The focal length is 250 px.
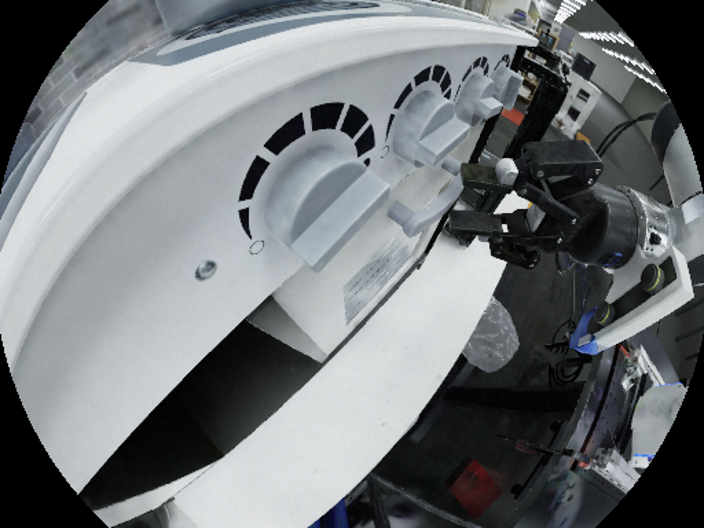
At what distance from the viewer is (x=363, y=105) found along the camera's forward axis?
73 mm

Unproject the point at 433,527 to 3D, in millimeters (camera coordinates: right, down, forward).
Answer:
(475, 1528, 783)

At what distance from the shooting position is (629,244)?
11.0cm

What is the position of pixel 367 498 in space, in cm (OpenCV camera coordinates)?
(8.5, 126.6, 90.6)

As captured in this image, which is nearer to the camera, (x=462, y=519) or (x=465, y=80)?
(x=465, y=80)

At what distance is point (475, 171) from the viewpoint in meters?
0.150

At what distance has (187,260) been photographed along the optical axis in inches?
2.37

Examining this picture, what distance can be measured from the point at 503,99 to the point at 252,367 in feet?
1.742

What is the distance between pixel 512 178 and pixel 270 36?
162 millimetres

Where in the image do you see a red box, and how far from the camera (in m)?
(477, 499), 0.790 m

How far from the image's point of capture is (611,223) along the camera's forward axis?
0.369ft

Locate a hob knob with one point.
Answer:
[334,187]

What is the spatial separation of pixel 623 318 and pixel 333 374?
0.486 m

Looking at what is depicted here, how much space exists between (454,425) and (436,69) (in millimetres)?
1503

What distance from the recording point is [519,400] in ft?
1.675

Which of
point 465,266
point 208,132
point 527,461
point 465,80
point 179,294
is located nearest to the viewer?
point 208,132

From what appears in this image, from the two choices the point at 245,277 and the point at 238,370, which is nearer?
the point at 245,277

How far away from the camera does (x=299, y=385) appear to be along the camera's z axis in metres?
0.395

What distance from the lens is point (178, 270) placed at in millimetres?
59
